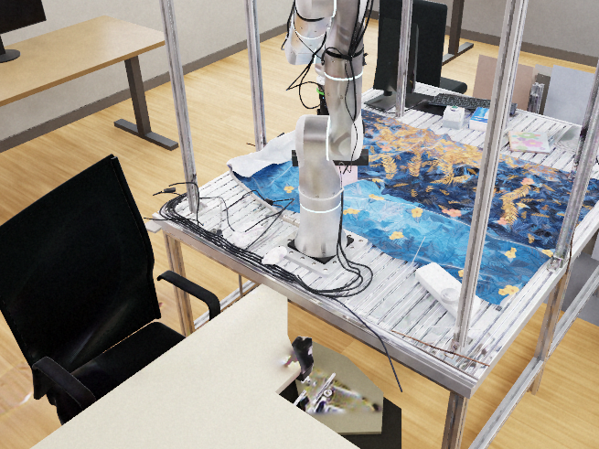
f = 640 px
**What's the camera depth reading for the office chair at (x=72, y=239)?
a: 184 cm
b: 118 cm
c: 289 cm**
a

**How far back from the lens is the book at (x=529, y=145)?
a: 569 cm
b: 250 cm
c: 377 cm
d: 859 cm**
b

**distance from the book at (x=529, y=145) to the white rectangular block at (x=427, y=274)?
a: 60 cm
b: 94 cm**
b

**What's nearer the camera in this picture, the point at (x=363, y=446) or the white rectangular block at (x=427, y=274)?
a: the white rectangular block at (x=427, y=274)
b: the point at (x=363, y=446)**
b

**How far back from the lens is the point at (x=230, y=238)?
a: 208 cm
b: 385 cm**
a

